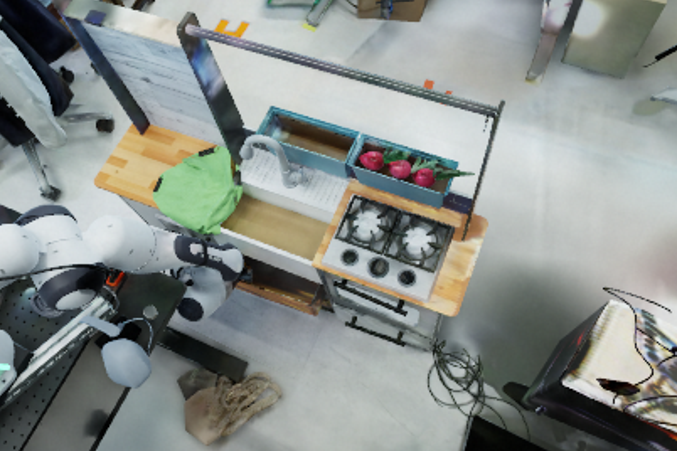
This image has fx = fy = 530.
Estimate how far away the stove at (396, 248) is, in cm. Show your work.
Physical size ≈ 29.5 cm
Edge pixels: (336, 227), (442, 265)
Apparent size = √((442 - 336)² + (265 - 227)²) = 113 px
Distance from the camera = focal length × physical size / apparent size = 530 × 29.5 / 113 = 138.4 cm
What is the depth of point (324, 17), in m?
2.58
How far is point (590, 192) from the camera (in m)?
2.07
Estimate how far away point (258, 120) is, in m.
2.34
